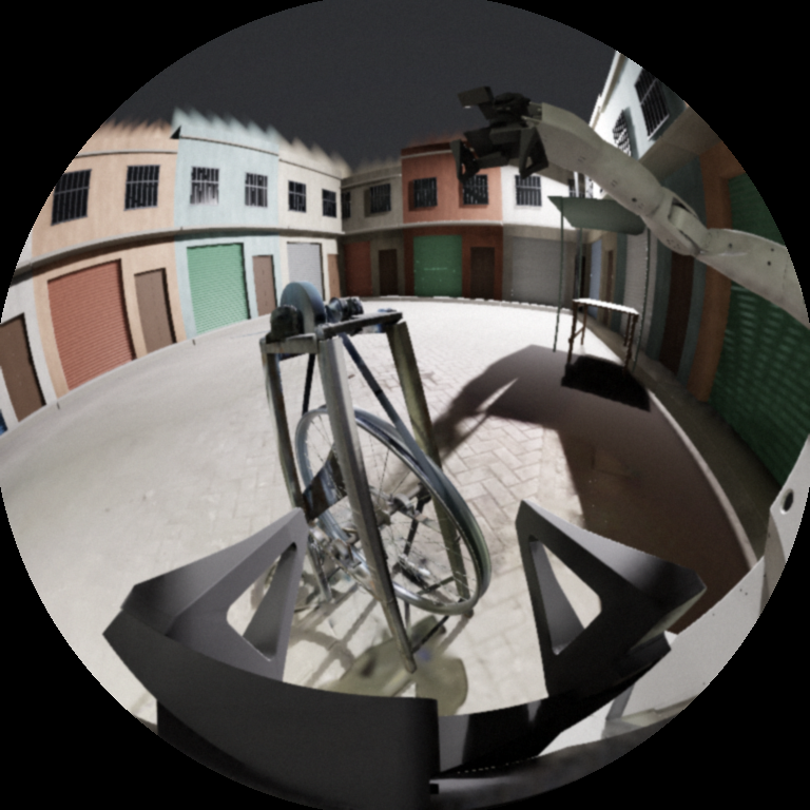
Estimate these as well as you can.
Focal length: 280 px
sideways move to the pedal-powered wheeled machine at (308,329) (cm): 15 to the left
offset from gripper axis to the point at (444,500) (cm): 6 to the right, 21 down
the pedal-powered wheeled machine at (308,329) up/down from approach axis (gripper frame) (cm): 4 up
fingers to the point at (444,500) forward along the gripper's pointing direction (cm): 25
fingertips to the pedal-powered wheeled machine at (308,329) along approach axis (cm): 33
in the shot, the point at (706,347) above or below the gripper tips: above
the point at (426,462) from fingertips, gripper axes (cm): 3 to the right, 16 down, 29 forward
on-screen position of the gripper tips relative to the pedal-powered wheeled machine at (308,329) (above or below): below
